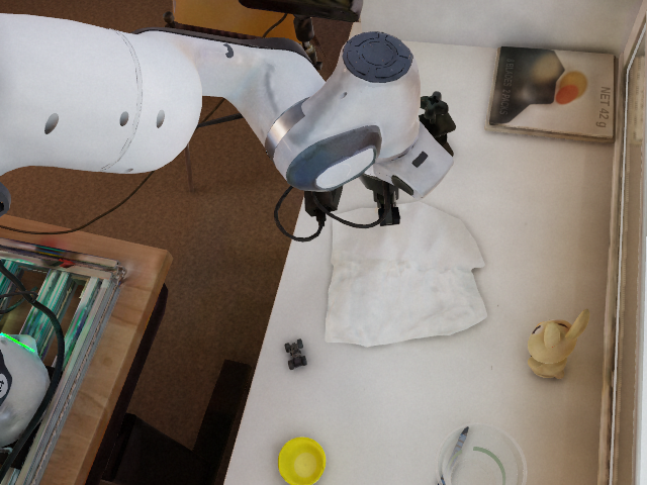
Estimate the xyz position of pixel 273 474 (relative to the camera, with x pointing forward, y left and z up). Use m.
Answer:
(0.851, 0.063, -0.292)

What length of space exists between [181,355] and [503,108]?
118.4 centimetres

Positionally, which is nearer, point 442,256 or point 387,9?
point 442,256

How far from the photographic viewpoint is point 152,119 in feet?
1.65

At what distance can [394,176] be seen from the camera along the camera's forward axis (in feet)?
2.56

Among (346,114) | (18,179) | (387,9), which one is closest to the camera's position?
(346,114)

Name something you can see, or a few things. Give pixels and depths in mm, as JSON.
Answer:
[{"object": "small black wheeled toy", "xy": [299, 360], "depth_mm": 902}, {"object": "yellow small cup", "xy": [308, 460], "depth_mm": 849}, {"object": "white wrinkled sheet", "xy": [424, 291], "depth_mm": 932}, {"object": "yellow bunny toy", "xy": [546, 334], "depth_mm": 760}]

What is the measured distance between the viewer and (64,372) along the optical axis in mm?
1002

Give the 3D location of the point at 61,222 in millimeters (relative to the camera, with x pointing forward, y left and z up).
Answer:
(2124, 824, 62)

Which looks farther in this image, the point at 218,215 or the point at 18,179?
the point at 18,179

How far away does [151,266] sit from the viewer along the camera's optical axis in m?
1.11

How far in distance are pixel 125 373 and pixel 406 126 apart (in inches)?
24.02

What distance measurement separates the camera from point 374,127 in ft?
2.27

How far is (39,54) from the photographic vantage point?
44.0 centimetres

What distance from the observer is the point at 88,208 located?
84.08 inches

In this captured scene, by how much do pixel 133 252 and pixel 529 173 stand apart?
2.115 feet

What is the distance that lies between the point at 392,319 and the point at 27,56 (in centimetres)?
60.7

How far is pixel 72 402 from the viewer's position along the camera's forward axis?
1.01 metres
